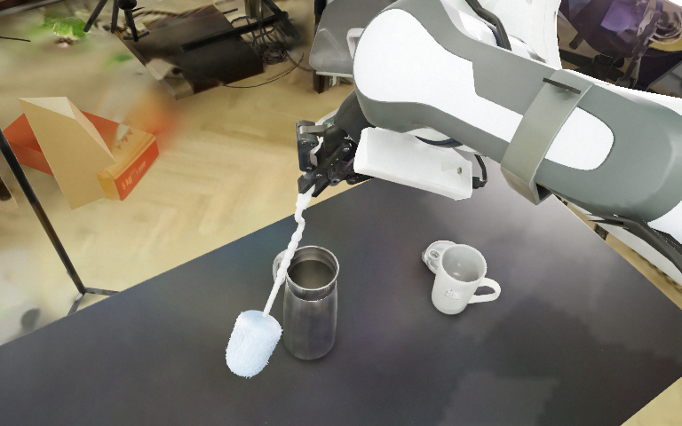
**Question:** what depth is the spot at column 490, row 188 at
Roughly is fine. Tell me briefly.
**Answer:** I'd say 134 cm.

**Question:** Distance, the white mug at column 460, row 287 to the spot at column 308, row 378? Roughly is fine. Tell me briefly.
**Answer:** The distance is about 31 cm.

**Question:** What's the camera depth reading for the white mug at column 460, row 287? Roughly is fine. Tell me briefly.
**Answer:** Approximately 103 cm.

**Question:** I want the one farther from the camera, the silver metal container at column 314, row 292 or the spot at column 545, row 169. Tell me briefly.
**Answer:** The silver metal container at column 314, row 292 is further away.

